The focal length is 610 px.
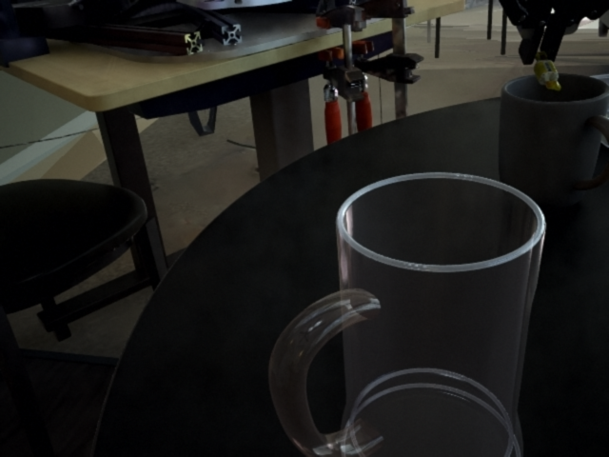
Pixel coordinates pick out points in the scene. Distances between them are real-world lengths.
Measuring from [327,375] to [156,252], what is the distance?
1.04 metres

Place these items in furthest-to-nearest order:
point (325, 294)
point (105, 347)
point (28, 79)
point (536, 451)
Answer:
1. point (105, 347)
2. point (28, 79)
3. point (325, 294)
4. point (536, 451)

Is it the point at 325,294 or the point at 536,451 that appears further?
the point at 325,294

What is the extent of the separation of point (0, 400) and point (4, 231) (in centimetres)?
50.6

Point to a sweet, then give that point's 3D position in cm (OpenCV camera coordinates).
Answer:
[544, 68], at (20.7, -13.8, 52.4)

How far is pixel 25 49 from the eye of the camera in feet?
2.93

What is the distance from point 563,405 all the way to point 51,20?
858 mm

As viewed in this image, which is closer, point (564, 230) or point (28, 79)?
point (564, 230)

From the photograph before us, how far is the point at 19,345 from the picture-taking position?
1.68 m

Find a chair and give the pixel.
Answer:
(78, 236)

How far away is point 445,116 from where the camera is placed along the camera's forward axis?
0.80m

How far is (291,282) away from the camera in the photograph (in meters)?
0.49

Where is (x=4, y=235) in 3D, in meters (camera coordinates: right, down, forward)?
(-0.604, 0.014, 1.224)

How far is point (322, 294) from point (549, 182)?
0.751ft

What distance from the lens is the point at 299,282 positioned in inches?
19.27

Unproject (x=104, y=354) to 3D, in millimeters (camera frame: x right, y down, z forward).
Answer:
(-531, 334, 1612)

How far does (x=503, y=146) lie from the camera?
0.55m

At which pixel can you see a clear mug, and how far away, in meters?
(458,334), 0.239 meters

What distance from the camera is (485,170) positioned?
0.64 metres

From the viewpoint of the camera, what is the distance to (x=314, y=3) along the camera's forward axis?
0.96 meters
